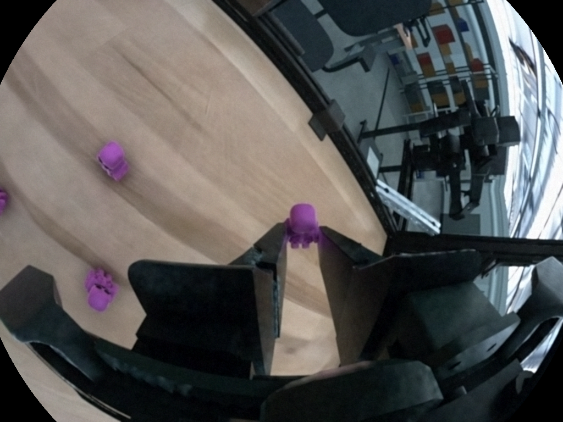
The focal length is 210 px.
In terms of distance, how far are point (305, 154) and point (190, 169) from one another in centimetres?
12.1

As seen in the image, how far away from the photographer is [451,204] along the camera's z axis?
1.665 ft

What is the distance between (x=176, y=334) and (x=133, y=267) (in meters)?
0.016

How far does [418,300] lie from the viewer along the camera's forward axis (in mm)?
35

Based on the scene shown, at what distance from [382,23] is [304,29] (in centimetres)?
41.5

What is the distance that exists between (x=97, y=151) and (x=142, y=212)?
5.0 centimetres

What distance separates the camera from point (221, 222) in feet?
0.500

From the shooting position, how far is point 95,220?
9.3cm

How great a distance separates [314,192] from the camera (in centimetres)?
22.3

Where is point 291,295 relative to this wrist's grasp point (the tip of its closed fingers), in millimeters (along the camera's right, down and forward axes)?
(1, 74, 93)

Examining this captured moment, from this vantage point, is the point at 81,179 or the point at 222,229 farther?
the point at 222,229

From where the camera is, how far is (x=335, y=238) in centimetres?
8.5

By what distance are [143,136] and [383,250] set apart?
15.72 inches

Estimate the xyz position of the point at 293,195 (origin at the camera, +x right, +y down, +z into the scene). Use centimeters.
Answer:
(1.2, -1.4, 20.3)

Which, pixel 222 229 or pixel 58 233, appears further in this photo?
pixel 222 229

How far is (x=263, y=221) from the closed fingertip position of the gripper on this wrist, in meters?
0.073

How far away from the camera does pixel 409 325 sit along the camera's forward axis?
3.3 cm

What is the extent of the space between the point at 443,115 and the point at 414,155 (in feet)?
0.486

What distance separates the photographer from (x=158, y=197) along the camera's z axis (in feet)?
0.396

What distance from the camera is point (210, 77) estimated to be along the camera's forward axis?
139mm

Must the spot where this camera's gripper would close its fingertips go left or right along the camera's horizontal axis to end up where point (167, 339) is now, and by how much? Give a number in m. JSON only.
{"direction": "left", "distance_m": 0.033}

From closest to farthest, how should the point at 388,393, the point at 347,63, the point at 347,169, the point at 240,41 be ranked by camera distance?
the point at 388,393
the point at 240,41
the point at 347,169
the point at 347,63

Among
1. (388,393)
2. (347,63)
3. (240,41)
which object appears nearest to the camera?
(388,393)

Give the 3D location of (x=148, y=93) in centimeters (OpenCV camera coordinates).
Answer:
(-9.0, -8.0, 10.9)

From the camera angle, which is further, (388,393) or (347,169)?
(347,169)

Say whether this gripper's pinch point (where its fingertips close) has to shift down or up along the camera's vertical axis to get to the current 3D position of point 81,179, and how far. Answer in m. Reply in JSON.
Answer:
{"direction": "up", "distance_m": 0.030}

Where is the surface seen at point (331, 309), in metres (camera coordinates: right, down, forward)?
(0.021, 0.041, 0.080)
